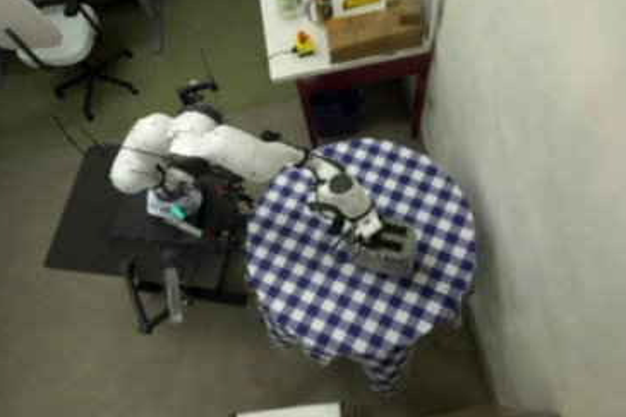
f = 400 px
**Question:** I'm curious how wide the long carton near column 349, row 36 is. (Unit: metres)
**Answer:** approx. 0.21 m

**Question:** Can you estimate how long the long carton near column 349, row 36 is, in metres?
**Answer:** approx. 0.43 m

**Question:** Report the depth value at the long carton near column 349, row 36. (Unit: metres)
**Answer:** approx. 1.86 m

